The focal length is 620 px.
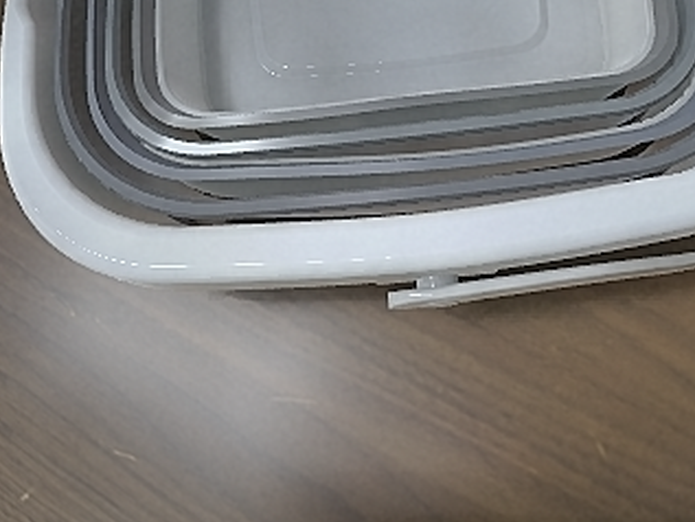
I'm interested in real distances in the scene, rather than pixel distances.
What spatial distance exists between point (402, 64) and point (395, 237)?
0.079 meters

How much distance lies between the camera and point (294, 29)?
0.195 metres

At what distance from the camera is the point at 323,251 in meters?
0.135

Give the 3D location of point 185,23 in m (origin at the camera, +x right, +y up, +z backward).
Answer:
(-0.053, 0.078, -0.188)

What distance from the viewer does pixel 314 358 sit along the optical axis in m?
0.180

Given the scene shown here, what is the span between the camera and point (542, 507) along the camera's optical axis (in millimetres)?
164

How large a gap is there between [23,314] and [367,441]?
0.128 meters

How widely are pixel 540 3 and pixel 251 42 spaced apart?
9.4cm

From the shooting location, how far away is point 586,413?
6.56 inches

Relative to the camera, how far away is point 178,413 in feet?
0.603

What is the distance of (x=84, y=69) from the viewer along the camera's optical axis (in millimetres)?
171

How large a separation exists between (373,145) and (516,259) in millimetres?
46

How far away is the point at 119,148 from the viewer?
157 millimetres

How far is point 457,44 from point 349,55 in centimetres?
3.3

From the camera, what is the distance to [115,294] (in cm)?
19.3

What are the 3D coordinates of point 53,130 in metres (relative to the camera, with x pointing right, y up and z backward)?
(-0.083, 0.039, -0.160)

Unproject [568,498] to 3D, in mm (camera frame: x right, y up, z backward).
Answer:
(65, -69, -163)
